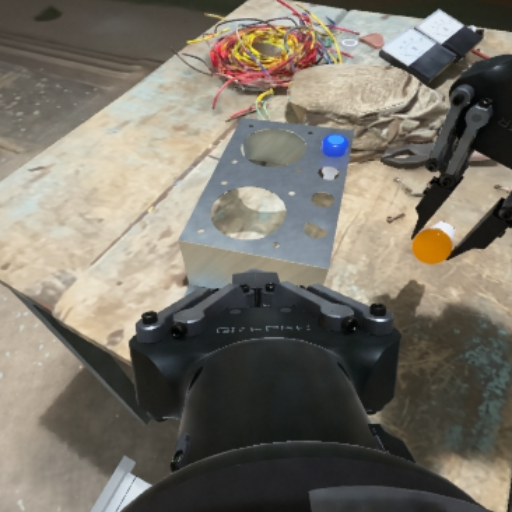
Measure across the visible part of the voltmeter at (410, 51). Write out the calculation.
Physical size: about 9.0 cm
Opposite edges: (391, 40), (442, 71)
Apparent size = sqrt((442 - 391)^2 + (71 - 40)^2) = 60 px
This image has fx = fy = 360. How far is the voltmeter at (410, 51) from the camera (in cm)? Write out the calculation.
Distance from the camera = focal length * physical size / apparent size = 360 * 9.0 / 60 = 54.0 cm
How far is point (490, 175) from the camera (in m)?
0.450
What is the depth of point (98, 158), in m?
0.511
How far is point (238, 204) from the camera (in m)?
0.441
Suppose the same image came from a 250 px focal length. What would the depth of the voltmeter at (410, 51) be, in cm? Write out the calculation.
Distance from the camera = focal length * physical size / apparent size = 250 * 9.0 / 60 = 37.5 cm
